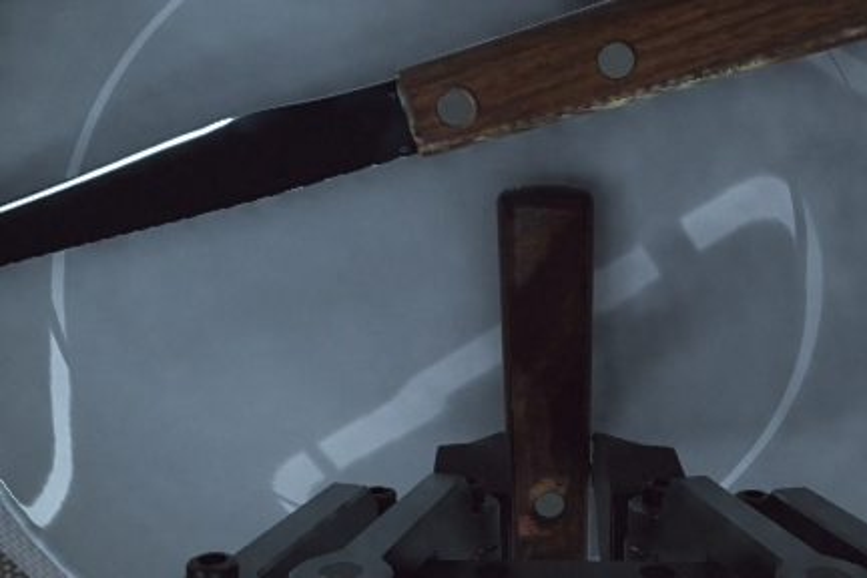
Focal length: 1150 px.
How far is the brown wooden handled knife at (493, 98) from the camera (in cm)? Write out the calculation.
Real span ≈ 1.6 cm
Endpoints: (478, 42), (503, 136)
Apparent span = √((503 − 478)² + (136 − 42)²) = 97 px
Distance = focal length × real span / apparent span = 1150 × 1.6 / 97 = 19.0 cm
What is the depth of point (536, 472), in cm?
22.5
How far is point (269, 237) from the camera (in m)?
0.22
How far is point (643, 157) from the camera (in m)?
0.21
